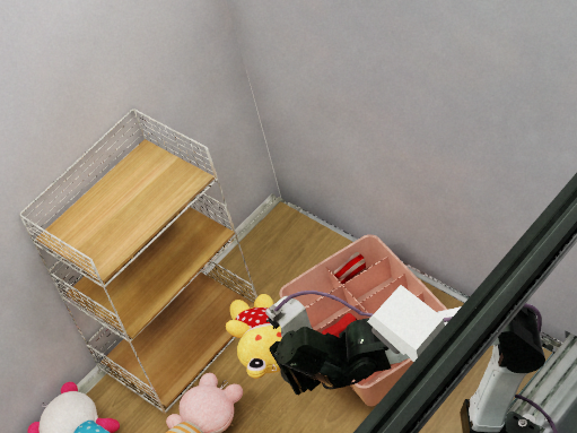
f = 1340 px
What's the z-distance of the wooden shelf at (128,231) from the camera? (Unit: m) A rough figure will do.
around 2.4 meters

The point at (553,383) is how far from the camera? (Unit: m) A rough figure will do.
around 2.5 meters

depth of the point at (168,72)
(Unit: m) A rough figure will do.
around 2.5 meters

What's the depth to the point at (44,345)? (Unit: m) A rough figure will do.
around 2.6 meters

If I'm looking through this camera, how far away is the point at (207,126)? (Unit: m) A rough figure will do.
around 2.7 meters

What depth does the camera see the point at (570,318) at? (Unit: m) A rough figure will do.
around 2.5 meters

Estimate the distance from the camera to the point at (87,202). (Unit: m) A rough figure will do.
around 2.5 meters

